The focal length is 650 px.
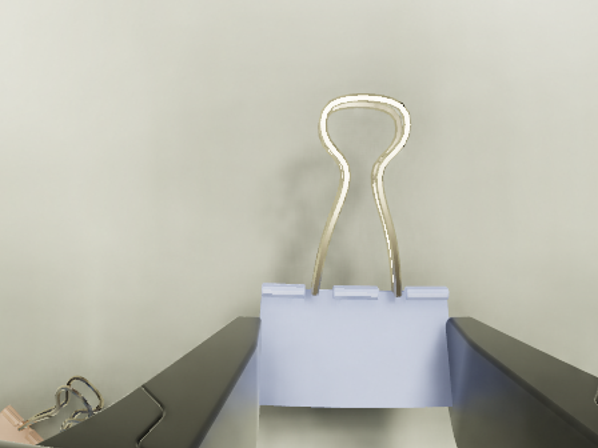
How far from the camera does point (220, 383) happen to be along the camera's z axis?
7.7cm

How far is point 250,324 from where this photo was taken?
0.101m

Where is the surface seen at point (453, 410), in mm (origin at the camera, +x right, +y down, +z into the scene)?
(25, 31, 100)

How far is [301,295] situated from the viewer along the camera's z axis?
10.9cm

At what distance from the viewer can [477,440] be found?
0.089 m

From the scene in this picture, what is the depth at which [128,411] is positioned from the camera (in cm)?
6.7

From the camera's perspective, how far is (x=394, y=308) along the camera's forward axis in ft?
0.360

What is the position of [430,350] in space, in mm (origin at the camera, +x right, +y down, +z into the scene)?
(22, 21, 106)

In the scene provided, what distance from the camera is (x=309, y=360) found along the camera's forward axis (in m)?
0.105

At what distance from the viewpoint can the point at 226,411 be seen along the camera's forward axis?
0.240ft

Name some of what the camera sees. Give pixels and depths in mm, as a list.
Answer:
- large light blue binder clip (317,350): 106 mm
